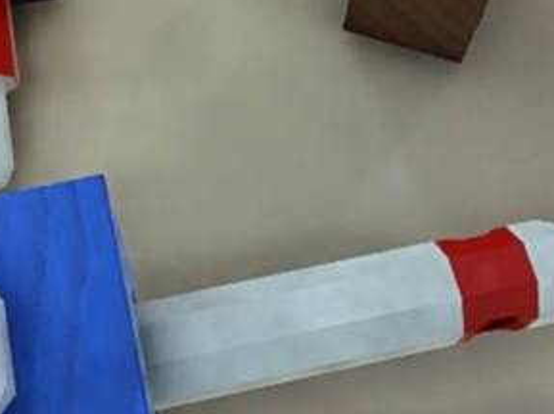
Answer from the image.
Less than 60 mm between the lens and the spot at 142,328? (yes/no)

no

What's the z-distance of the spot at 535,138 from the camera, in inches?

Its depth is about 7.1 in.

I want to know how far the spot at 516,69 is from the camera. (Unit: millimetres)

185 mm from the camera.

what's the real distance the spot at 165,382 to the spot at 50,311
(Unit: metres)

Looks like 0.025 m.

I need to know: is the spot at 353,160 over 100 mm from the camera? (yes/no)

yes

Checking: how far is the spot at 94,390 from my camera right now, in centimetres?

Depth: 10.3 cm.

